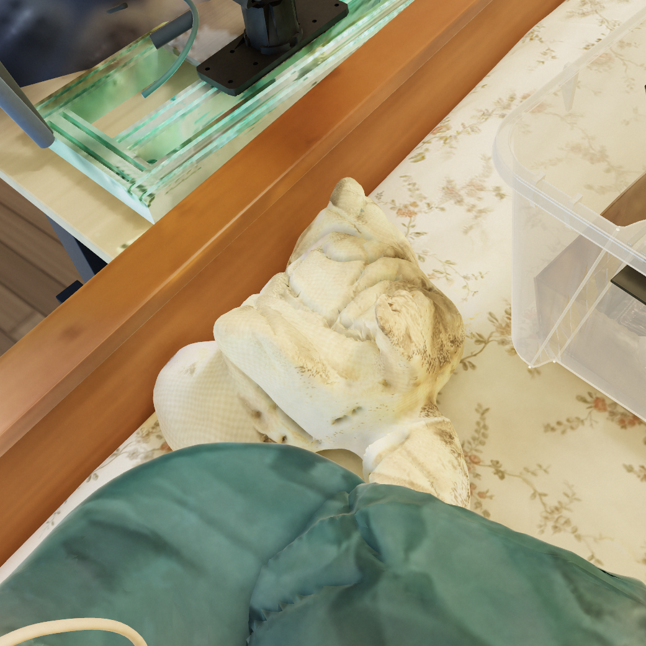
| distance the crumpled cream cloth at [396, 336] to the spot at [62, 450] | 321 mm |
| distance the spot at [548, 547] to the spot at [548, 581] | 16 mm |
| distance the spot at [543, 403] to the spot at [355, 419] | 189 mm |
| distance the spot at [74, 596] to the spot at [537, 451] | 440 mm |
